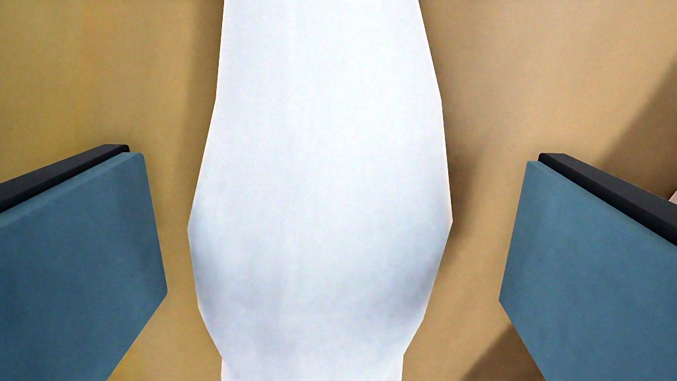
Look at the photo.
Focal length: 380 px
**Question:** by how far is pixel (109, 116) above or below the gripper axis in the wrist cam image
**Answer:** 0.7 inches up

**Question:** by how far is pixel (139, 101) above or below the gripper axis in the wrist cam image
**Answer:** 0.8 inches up

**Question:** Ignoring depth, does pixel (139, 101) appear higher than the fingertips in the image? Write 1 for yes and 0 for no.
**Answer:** 1

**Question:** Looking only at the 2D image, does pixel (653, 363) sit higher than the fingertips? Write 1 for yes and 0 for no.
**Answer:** 0

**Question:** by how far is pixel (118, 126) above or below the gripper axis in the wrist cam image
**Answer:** 0.6 inches up

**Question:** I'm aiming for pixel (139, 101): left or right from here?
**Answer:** left

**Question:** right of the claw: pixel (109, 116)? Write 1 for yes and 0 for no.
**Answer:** 0

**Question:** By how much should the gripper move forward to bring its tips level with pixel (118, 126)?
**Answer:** roughly 0.7 inches

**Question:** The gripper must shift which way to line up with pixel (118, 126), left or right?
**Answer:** left

